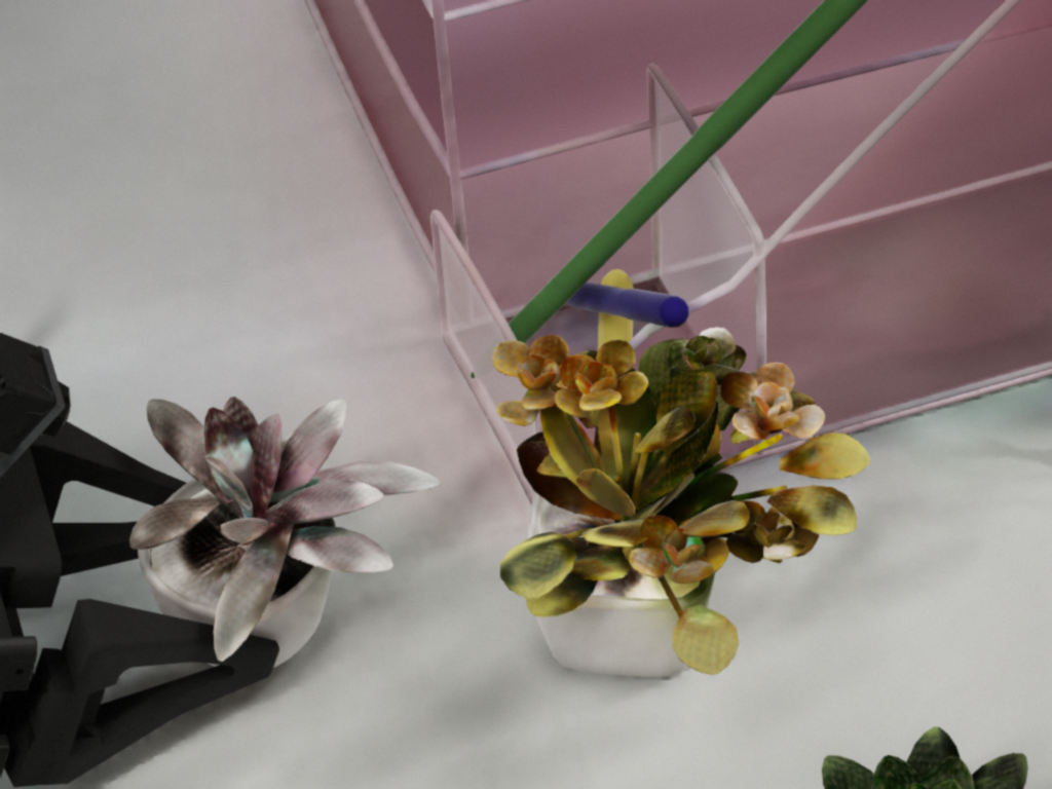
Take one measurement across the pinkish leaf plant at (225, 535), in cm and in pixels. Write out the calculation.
True span: about 8.9 cm
Edges: (161, 612), (342, 399)
Span in the image = sqrt((342 - 161)^2 + (612 - 399)^2) = 280 px
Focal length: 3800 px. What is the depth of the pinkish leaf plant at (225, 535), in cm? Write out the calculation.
Distance = focal length * true span / span in the image = 3800 * 8.9 / 280 = 120.8 cm
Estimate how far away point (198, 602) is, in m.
1.196
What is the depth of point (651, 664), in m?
1.224
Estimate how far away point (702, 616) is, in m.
1.130
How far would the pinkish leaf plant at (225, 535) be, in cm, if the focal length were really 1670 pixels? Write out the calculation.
Distance = focal length * true span / span in the image = 1670 * 8.9 / 280 = 53.1 cm
